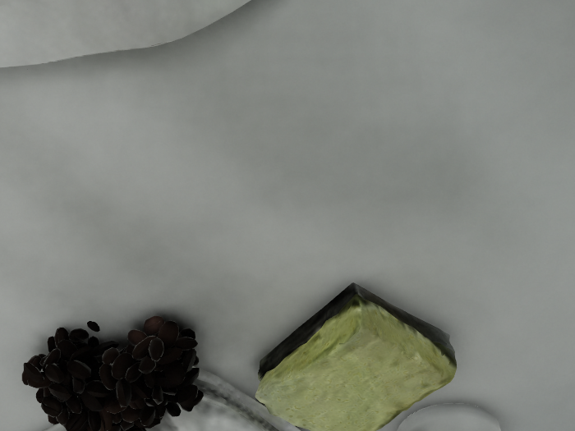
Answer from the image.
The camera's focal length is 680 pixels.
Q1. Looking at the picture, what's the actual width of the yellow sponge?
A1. ~0.065 m

